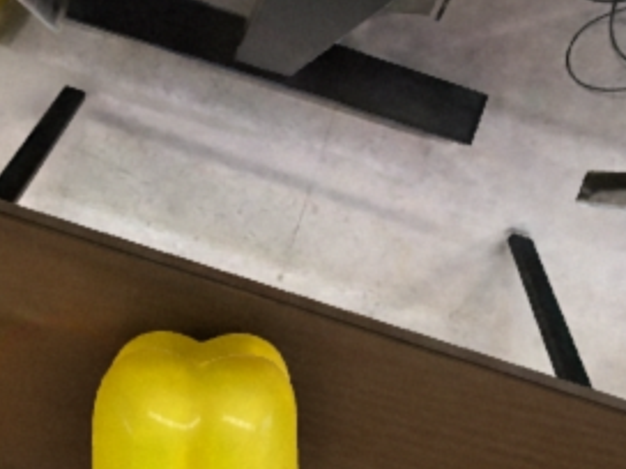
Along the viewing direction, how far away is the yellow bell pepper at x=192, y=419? Somewhere near 96 millimeters.
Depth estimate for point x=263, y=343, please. About 120 millimeters.
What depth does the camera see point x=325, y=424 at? Depth: 140 millimeters.
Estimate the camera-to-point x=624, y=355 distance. It's roughly 981 millimeters from the lens.
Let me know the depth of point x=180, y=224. 810 millimeters, roughly.
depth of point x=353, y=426 I'd say 141 millimeters.
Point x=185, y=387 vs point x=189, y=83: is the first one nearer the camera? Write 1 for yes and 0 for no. 1
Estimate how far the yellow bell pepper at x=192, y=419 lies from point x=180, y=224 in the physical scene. Around 737 millimeters.
